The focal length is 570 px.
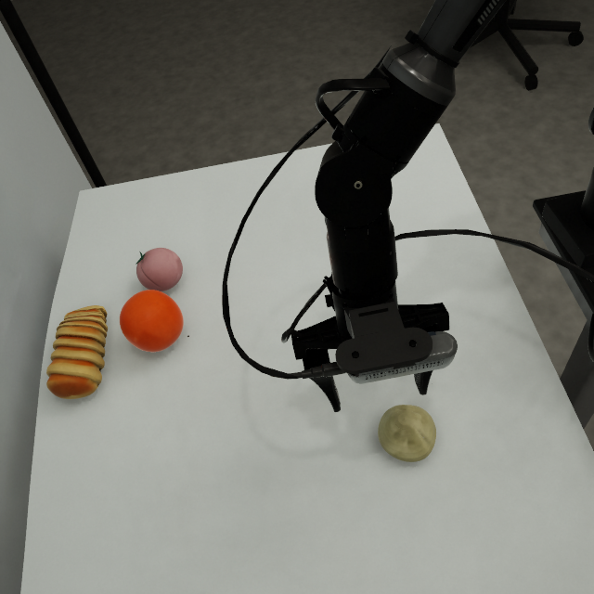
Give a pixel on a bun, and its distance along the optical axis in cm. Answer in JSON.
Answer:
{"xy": [402, 423], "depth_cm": 58.0}

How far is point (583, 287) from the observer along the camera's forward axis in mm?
609

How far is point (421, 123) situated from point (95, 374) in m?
0.488

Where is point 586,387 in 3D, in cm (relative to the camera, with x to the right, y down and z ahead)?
(34.9, 10.9, 68.5)

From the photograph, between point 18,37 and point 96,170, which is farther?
point 96,170

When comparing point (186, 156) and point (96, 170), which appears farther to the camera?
point (186, 156)

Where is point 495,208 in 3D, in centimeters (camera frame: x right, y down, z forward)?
(65.0, -29.1, 186.3)

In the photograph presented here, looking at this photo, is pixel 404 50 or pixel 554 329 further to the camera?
pixel 554 329

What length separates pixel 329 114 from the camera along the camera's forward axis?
16.98 inches

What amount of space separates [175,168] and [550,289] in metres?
1.419

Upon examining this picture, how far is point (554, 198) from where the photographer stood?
2.269ft

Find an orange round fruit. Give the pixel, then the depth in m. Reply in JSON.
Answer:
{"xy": [142, 314], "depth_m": 0.678}

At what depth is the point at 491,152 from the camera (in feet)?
6.655

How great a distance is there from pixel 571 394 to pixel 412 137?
0.471 m

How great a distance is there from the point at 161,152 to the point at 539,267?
1490mm

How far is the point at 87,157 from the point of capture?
1.306 meters

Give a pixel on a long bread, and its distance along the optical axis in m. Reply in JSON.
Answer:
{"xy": [82, 378], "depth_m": 0.676}

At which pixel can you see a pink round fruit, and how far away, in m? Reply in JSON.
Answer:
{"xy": [160, 274], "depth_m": 0.754}

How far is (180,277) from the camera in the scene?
0.782 metres

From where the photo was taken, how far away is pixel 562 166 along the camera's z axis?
6.359 ft

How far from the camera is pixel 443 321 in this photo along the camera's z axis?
1.701 ft
